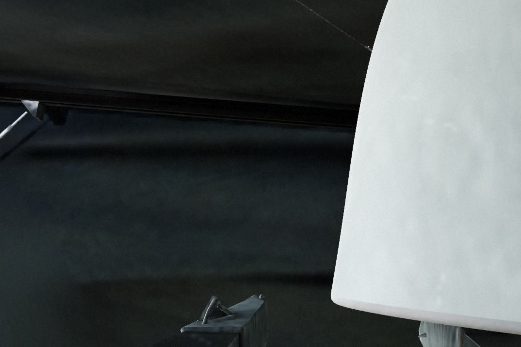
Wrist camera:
tool-frame move to the point at (267, 18): 57 millimeters to the left, 17 millimeters up, 433 millimeters forward
the point at (197, 15) vertical misalignment, end effector frame: 20 millimeters up
gripper approach distance the point at (197, 15): 428 millimeters
